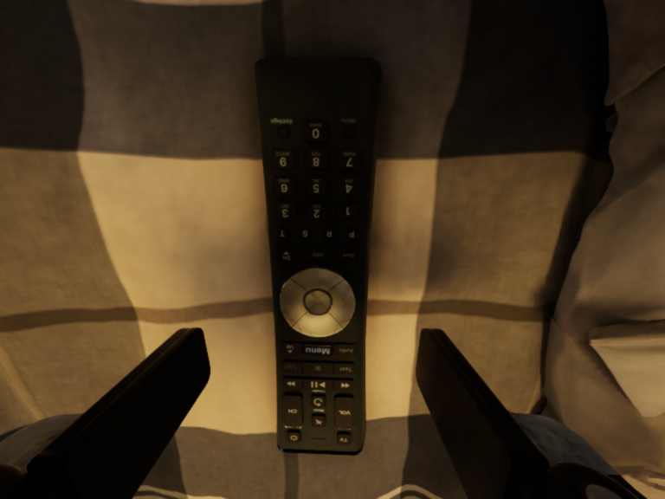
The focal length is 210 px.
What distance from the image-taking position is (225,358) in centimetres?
12.0

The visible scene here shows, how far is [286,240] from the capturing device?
0.090m

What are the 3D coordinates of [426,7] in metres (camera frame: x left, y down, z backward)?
(-0.035, -0.091, -0.081)

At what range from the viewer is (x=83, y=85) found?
87 millimetres

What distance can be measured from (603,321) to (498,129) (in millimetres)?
90

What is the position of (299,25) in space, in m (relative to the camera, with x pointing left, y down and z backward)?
(0.013, -0.089, -0.085)

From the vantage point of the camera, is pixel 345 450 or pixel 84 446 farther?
pixel 345 450

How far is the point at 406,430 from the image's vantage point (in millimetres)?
140

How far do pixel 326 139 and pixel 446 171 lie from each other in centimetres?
6.0

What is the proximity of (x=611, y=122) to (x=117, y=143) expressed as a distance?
0.204 metres

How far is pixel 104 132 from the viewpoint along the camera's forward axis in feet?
0.288

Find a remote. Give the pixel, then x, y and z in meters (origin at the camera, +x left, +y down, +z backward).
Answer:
[314, 313], at (0.008, 0.029, -0.097)

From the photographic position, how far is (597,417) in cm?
9.7

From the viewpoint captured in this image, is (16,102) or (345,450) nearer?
(16,102)

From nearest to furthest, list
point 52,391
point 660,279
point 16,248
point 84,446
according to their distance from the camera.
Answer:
point 84,446
point 660,279
point 16,248
point 52,391

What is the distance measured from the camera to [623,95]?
76mm

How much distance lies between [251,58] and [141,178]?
7.1cm

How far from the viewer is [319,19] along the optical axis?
0.083m
